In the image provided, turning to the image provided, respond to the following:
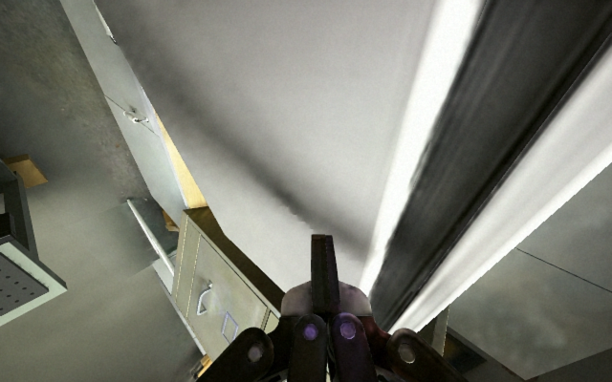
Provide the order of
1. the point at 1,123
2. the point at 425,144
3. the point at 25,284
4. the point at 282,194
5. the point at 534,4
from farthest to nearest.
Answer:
the point at 1,123, the point at 25,284, the point at 282,194, the point at 425,144, the point at 534,4

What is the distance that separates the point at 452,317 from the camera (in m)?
1.043

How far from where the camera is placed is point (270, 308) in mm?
477

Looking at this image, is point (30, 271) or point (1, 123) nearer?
point (30, 271)

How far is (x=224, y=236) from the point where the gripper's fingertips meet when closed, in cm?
58.9

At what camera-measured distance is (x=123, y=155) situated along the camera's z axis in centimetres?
124.9

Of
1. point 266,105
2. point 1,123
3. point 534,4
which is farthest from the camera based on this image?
point 1,123

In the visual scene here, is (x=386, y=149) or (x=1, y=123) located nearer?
(x=386, y=149)

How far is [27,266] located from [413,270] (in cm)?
84.7

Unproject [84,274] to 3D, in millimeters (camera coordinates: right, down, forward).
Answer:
(-1405, 531, 1368)

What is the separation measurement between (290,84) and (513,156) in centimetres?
7.3

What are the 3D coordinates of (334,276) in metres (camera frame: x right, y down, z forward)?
(0.012, 0.036, 0.091)

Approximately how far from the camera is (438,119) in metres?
0.066

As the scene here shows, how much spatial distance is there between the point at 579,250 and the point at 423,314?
2.981 ft

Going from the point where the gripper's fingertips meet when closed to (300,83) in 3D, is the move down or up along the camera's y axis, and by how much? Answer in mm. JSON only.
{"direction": "up", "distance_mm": 67}

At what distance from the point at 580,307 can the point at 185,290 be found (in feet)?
4.202

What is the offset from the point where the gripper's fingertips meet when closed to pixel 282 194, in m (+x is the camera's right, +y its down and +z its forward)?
(-0.023, -0.027, 0.019)

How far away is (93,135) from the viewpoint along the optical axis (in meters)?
1.115

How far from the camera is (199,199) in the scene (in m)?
0.729

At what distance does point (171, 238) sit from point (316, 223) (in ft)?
6.424

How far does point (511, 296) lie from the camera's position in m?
0.813

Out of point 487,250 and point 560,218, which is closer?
point 487,250

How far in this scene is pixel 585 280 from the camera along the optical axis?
64.6cm

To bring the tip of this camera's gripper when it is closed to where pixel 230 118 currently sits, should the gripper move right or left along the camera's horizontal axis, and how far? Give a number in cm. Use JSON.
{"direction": "left", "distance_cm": 5.2}

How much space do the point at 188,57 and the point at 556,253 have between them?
1033 millimetres

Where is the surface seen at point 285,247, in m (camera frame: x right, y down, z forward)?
(-0.018, 0.051, 0.193)

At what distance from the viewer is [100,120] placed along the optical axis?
43.83 inches
